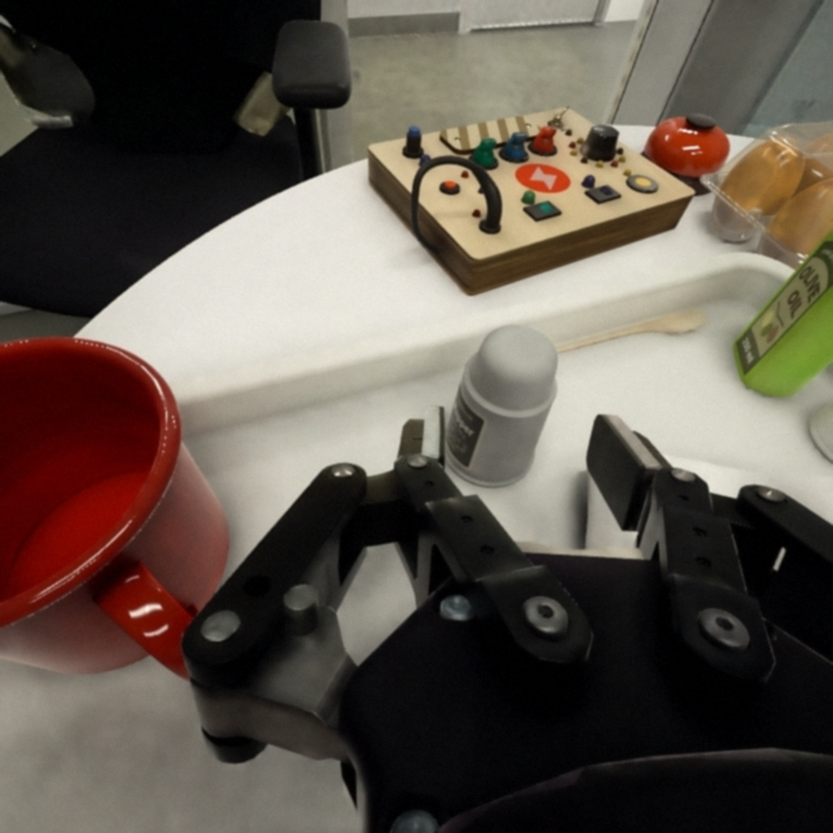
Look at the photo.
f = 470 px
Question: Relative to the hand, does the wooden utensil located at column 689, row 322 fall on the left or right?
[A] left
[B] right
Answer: B

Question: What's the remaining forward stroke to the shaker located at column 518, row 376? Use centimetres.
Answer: 0.7cm

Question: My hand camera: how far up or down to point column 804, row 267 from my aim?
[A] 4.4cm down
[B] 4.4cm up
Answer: B

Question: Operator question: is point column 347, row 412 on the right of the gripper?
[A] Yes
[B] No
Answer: B

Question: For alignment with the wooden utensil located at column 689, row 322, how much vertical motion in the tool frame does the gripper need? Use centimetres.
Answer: 0.6cm up

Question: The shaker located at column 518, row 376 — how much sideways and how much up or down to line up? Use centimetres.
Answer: 0.1cm to the right / 1.8cm up

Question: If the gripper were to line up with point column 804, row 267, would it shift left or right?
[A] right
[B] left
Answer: A

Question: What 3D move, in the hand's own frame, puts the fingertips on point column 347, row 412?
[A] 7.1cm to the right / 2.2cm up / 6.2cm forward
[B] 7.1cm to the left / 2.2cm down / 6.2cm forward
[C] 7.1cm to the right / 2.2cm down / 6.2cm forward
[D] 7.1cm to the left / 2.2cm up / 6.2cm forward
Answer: B

